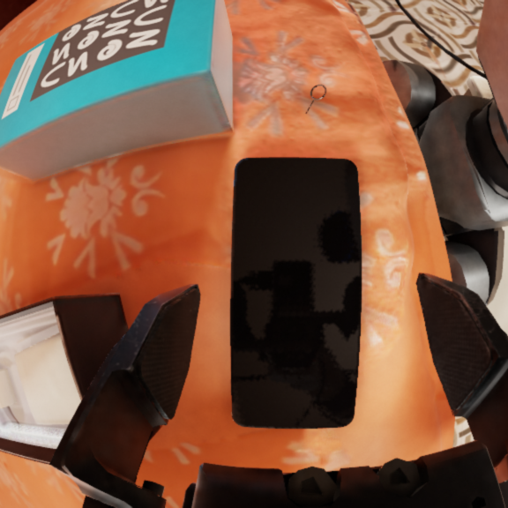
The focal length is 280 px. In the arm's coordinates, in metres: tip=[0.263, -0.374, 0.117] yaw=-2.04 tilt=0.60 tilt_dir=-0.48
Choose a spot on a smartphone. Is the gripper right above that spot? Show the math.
Smartphone: at (314, 345)
Going straight down, the gripper lands at: (302, 284)
Error right in the picture: about 0.007 m
Error up in the picture: about -0.034 m
Picture right, in the arm's axes = (cos(yaw), sin(yaw)) = (cos(-2.04), sin(-2.04)) = (-0.452, -0.892)
Picture up, in the arm's axes = (-sin(yaw), cos(yaw)) = (0.892, -0.452)
Move = error right * picture right + error up * picture up = 0.007 * (-0.452, -0.892) + (-0.034) * (0.892, -0.452) = (-0.033, 0.009) m
New position = tip + move = (0.263, -0.374) + (-0.033, 0.009) = (0.230, -0.365) m
Length of the move = sqrt((-0.033)^2 + 0.009^2) = 0.034 m
Lined up (within 0.02 m)? 0.034 >= 0.02, so no
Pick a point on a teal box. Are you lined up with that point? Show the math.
Teal box: at (110, 63)
Going straight down, the gripper lands at: (302, 284)
Error right in the picture: about -0.103 m
Error up in the picture: about 0.117 m
Picture right, in the arm's axes = (cos(yaw), sin(yaw)) = (cos(-2.04), sin(-2.04)) = (-0.452, -0.892)
Picture up, in the arm's axes = (-sin(yaw), cos(yaw)) = (0.892, -0.452)
Move = error right * picture right + error up * picture up = -0.103 * (-0.452, -0.892) + 0.117 * (0.892, -0.452) = (0.151, 0.039) m
New position = tip + move = (0.263, -0.374) + (0.151, 0.039) = (0.414, -0.335) m
Length of the move = sqrt(0.151^2 + 0.039^2) = 0.156 m
Lined up (within 0.02 m)? 0.156 >= 0.02, so no
